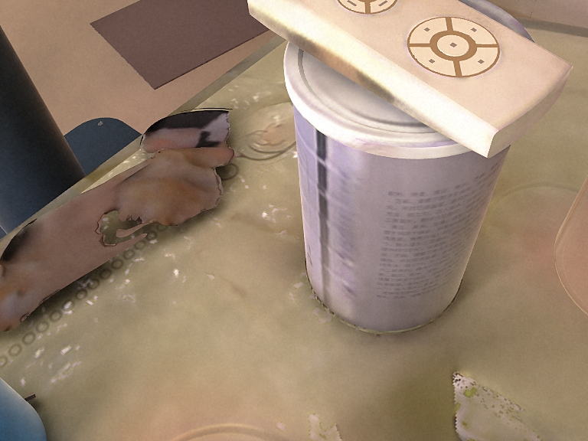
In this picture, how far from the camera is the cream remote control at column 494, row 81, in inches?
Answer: 7.6 inches
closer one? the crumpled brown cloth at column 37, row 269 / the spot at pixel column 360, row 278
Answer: the spot at pixel column 360, row 278
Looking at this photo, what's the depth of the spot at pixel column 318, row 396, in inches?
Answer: 12.4 inches
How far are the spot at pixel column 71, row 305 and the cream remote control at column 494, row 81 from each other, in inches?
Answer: 11.5 inches
